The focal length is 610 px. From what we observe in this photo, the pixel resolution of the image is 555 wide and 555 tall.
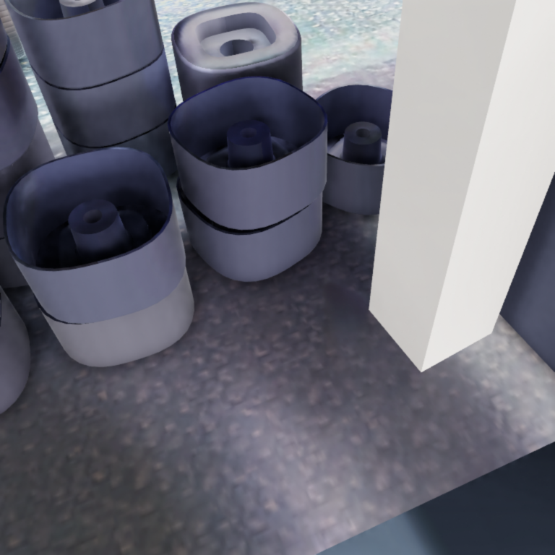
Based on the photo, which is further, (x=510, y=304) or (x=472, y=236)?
(x=510, y=304)

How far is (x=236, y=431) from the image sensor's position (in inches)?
12.30

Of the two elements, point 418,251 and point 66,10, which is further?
point 66,10

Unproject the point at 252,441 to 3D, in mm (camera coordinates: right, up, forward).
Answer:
(-13, -83, 308)

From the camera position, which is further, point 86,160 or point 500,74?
point 86,160

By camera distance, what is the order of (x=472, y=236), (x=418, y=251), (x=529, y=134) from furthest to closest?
(x=418, y=251), (x=472, y=236), (x=529, y=134)

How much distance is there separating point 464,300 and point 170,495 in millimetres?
169

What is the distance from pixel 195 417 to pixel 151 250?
93 millimetres

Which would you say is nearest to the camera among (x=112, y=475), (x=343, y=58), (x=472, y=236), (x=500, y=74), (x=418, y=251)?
(x=500, y=74)

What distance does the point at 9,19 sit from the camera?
0.495 meters

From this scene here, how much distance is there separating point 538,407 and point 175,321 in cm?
19.5

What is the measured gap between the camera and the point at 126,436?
1.029 ft

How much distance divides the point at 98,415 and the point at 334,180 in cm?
20.0

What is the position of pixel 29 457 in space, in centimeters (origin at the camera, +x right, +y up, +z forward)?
(-12.5, -9.1, 30.9)

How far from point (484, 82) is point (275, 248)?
7.08 inches

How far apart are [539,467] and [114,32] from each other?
1.055 feet

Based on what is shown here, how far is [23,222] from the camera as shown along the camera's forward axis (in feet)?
1.046

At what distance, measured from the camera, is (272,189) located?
321mm

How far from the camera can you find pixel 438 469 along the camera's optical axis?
29.5cm

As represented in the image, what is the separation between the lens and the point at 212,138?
0.380 meters

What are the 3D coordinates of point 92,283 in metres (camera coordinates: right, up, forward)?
(-0.085, -0.003, 0.283)

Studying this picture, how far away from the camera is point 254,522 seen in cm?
28.3

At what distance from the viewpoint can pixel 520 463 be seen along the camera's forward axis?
299mm
